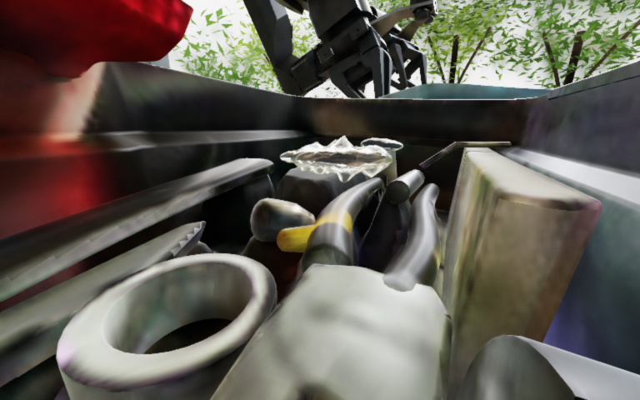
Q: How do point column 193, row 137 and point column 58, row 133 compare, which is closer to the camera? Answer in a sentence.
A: Of point column 58, row 133 and point column 193, row 137, the one nearer the lens is point column 58, row 133.
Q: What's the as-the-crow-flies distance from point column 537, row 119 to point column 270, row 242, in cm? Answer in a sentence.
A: Taking depth into account, point column 537, row 119 and point column 270, row 242 are 12.3 centimetres apart.
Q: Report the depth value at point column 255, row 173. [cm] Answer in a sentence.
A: The camera sees point column 255, row 173 at a depth of 10.2 centimetres.
